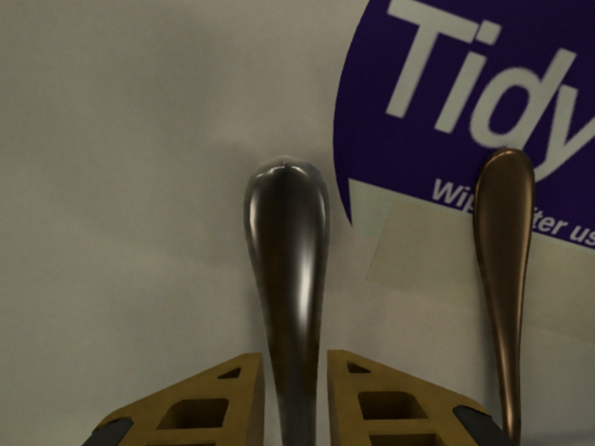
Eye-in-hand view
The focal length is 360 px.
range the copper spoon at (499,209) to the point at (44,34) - 12.2 centimetres
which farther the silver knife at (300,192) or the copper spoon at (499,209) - the copper spoon
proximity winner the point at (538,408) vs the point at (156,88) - the point at (156,88)
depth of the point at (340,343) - 12.5 centimetres
